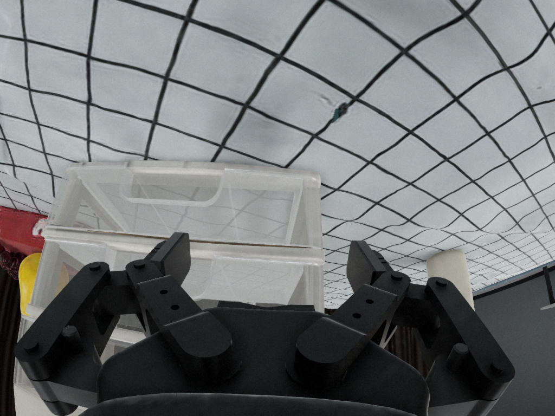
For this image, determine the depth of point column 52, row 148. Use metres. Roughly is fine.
0.18 metres.

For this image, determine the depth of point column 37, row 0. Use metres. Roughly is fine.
0.08 metres.

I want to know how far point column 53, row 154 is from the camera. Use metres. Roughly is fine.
0.19 metres.

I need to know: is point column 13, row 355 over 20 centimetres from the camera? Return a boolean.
True

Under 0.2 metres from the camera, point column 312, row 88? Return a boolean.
True

